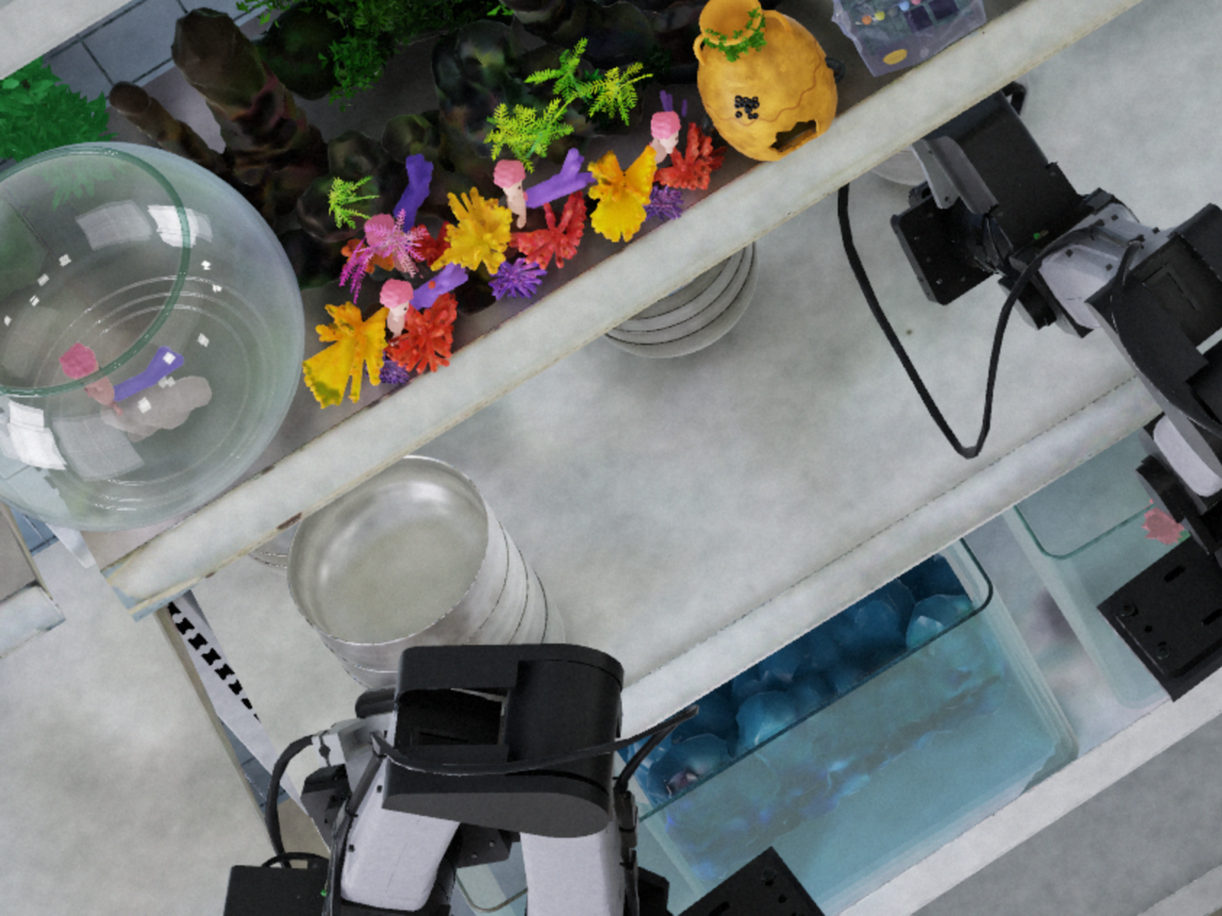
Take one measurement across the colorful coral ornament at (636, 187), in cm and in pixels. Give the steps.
Physical span: about 8.8 cm
Opposite edges: (595, 230), (696, 127)
Span in pixels = sqrt((696 - 595)^2 + (230 - 127)^2) = 144 px
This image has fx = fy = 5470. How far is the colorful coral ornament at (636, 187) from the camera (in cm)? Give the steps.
Depth = focal length * physical span / span in pixels = 5470 * 8.8 / 144 = 334.3 cm
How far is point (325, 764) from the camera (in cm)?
330.5
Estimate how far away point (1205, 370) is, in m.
3.014
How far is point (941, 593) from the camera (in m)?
3.797
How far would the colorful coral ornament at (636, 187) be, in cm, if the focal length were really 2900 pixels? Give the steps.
Depth = focal length * physical span / span in pixels = 2900 * 8.8 / 144 = 177.2 cm
